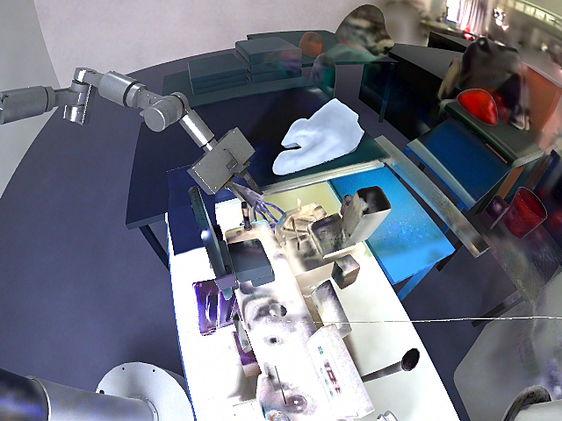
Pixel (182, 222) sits seventy-nine centimetres from the camera.
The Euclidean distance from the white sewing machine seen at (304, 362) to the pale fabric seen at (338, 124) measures ninety-three centimetres.
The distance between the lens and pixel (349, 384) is twenty-six centimetres.
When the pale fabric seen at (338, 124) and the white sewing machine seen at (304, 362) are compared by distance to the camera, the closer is the white sewing machine.
